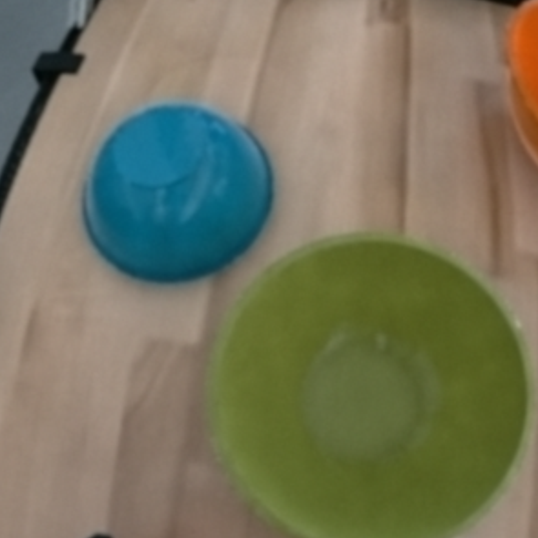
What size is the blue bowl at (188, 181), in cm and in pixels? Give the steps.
Physical span ≈ 13.7 cm
Edges: (135, 278), (218, 112)
Span in pixels = √((218 − 135)² + (278 − 112)²) = 186 px
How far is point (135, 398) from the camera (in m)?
0.327
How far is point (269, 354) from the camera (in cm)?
31.7
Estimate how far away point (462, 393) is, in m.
0.317
